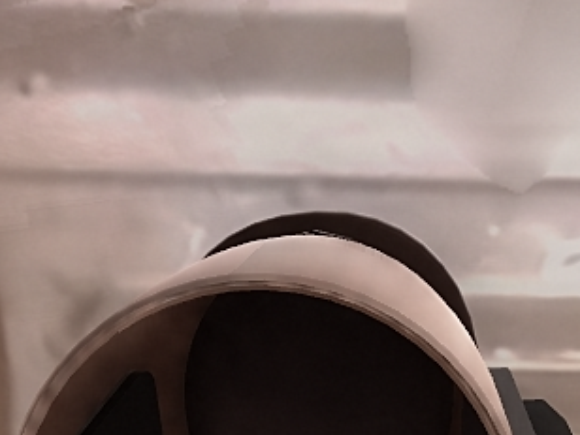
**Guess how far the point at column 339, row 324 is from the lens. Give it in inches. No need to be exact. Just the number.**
5

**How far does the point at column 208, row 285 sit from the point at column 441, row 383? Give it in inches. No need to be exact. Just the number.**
3

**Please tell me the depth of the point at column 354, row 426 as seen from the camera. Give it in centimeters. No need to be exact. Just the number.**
13

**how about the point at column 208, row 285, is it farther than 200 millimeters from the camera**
no

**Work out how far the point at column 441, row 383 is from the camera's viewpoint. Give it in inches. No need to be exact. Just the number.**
5

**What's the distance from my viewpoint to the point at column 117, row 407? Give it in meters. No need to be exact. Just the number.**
0.10

